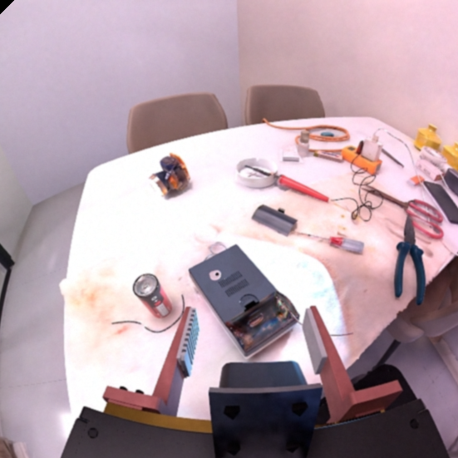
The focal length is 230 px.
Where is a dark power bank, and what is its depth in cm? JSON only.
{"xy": [451, 175], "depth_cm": 44.6}
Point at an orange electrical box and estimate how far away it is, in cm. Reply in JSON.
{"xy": [365, 163], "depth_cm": 48.7}
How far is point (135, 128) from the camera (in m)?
0.786
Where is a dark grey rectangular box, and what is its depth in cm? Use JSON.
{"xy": [219, 274], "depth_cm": 26.9}
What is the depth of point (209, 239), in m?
0.354
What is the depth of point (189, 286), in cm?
29.8
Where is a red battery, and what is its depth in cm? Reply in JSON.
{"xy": [153, 288], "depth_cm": 23.2}
